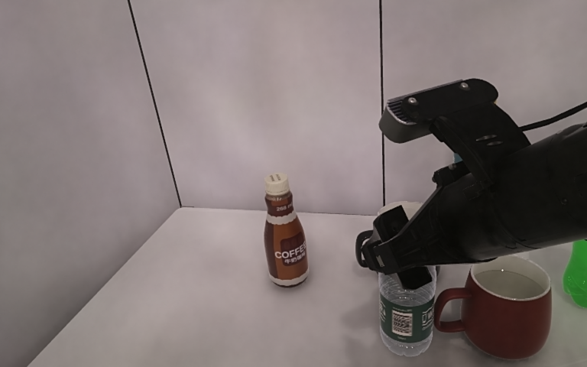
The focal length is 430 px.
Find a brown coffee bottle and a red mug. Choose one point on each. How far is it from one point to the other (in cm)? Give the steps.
Brown coffee bottle: pixel (286, 260), depth ≈ 59.1 cm
Red mug: pixel (510, 330), depth ≈ 44.7 cm
Offset in the image plane ≈ 23.9 cm
Depth offset = 59.1 - 44.7 = 14.4 cm
Straight-line distance = sqrt(offset in the image plane^2 + depth offset^2) = sqrt(23.9^2 + 14.4^2) = 27.9 cm
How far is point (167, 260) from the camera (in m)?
0.714
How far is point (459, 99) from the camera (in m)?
0.277
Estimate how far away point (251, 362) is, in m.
0.510
